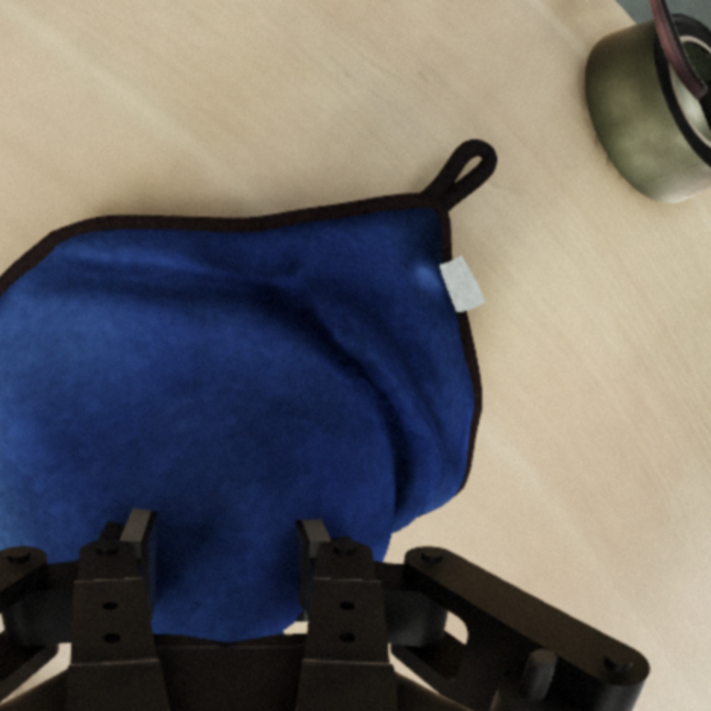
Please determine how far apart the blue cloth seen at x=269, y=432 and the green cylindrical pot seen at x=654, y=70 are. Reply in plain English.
A straight line from the blue cloth seen at x=269, y=432 to the green cylindrical pot seen at x=654, y=70 would be 22.9 centimetres long.
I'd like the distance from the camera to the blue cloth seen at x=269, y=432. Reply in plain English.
The estimated depth of the blue cloth seen at x=269, y=432 from the camera is 14.5 centimetres.
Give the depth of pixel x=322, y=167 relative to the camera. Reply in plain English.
Pixel x=322, y=167 sits 21.9 centimetres from the camera.
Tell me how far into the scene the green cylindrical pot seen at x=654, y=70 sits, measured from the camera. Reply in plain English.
In camera coordinates, the green cylindrical pot seen at x=654, y=70 has a depth of 20.2 centimetres.
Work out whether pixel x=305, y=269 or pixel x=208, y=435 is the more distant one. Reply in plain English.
Between pixel x=208, y=435 and pixel x=305, y=269, the one that lies farther from the camera is pixel x=305, y=269.
